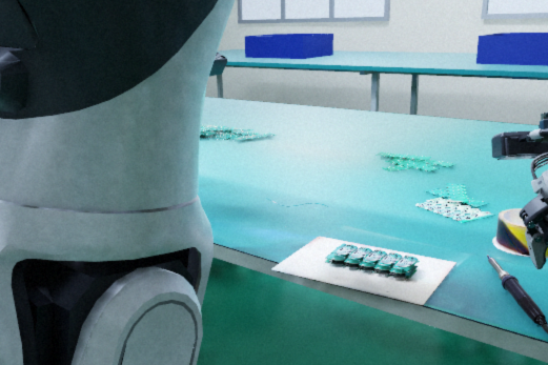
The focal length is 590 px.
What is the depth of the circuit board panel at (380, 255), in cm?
79.2
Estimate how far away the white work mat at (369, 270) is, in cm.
78.8
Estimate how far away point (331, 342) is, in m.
2.025
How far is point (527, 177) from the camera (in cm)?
117.6
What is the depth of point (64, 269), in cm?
50.8
